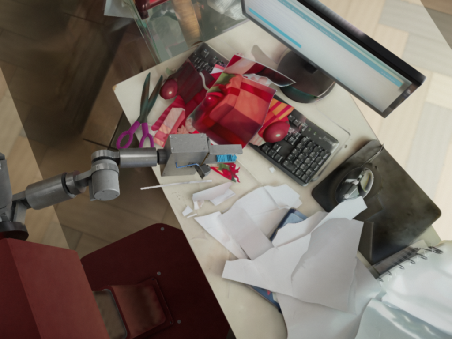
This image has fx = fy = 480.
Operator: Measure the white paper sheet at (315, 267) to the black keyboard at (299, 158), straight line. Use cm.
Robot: Around 26.8 cm
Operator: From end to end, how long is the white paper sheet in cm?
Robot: Around 20.2 cm
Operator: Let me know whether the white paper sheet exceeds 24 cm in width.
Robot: No
